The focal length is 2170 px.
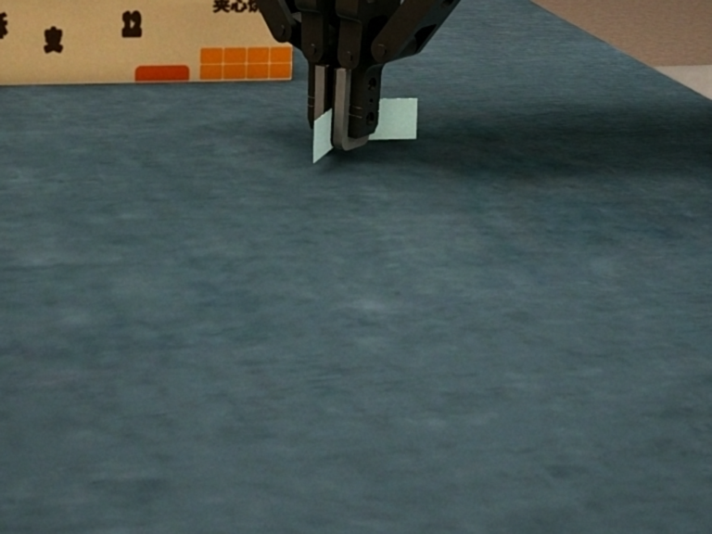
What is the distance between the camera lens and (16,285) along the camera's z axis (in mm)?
803

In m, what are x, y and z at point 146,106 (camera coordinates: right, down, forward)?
(-0.102, -0.079, 1.063)

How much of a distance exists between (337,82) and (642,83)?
24.4 centimetres

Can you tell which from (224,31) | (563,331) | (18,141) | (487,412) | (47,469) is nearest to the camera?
(47,469)

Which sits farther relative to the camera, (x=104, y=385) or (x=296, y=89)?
(x=296, y=89)

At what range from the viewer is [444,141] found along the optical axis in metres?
1.026

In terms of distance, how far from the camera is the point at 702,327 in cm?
79.3

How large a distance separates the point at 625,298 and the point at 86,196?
239mm

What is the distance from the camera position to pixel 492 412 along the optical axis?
706mm

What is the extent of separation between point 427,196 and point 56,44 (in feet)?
0.818

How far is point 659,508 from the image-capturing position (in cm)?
64.0

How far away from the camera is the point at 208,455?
2.170 ft

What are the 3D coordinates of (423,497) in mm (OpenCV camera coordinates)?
(20, 68, 640)

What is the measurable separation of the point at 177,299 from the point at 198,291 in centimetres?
1.3

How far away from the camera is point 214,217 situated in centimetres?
89.4

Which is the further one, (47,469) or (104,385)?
(104,385)

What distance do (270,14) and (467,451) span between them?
363mm

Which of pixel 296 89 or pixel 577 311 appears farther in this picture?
pixel 296 89

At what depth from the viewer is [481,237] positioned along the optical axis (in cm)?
88.4

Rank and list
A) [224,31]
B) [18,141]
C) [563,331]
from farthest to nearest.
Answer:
[224,31] → [18,141] → [563,331]

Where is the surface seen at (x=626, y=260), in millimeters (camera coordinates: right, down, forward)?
(108, -3, 865)

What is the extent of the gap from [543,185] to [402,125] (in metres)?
0.082

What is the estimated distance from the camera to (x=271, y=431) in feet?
2.236
